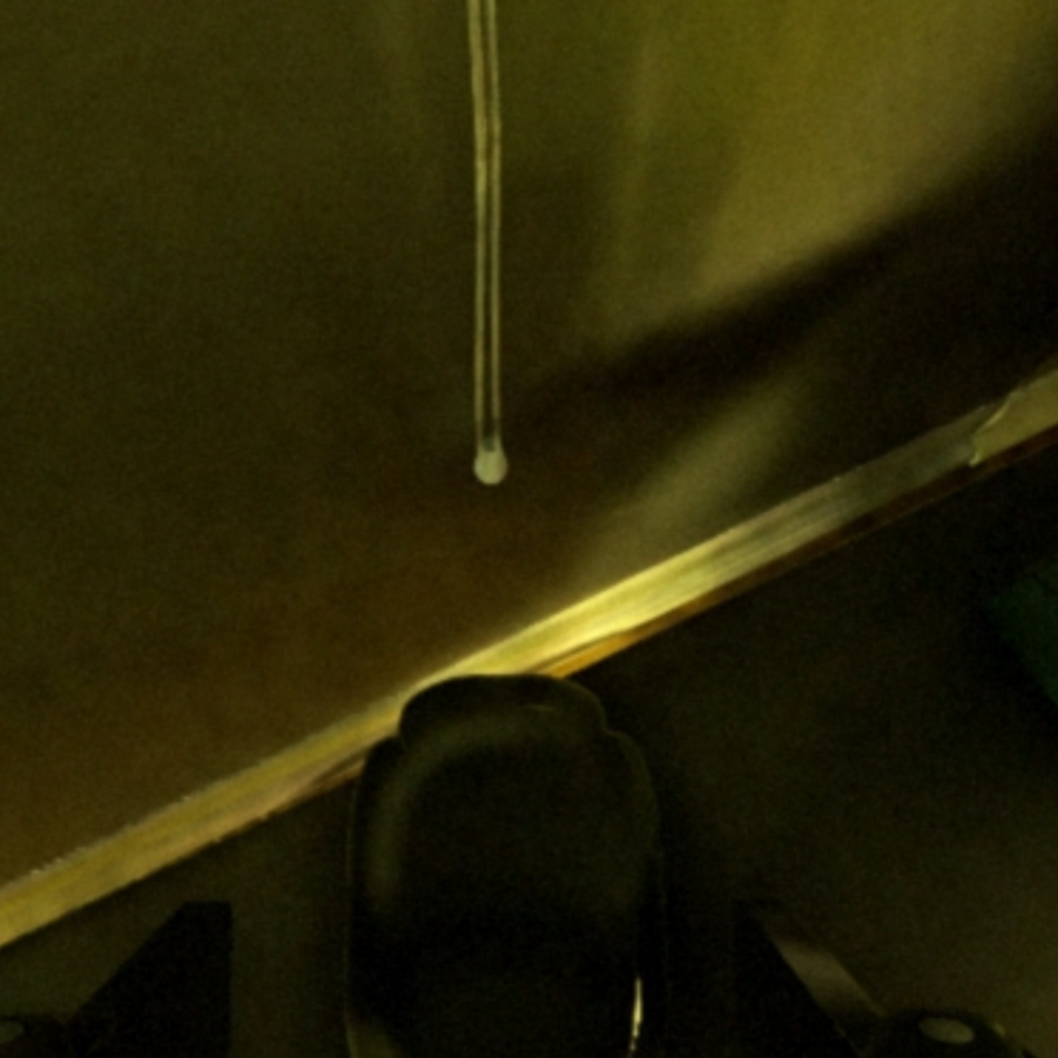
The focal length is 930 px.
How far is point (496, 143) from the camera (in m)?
0.175
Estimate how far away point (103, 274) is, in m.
0.184
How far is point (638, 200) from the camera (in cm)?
25.0
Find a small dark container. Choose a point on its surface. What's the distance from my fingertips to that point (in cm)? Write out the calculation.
Where the fingertips would meet: at (485, 957), depth: about 13.2 cm
Small dark container: at (533, 874), depth: about 12.9 cm
Forward = object depth - fingertip depth = 12.9 - 13.2 = -0.3 cm
Right of the fingertips: about 0.7 cm
Down from the fingertips: about -1.3 cm
Total distance = sqrt(forward^2 + right^2 + down^2) = sqrt((-0.3)^2 + 0.7^2 + (-1.3)^2) = 1.5 cm
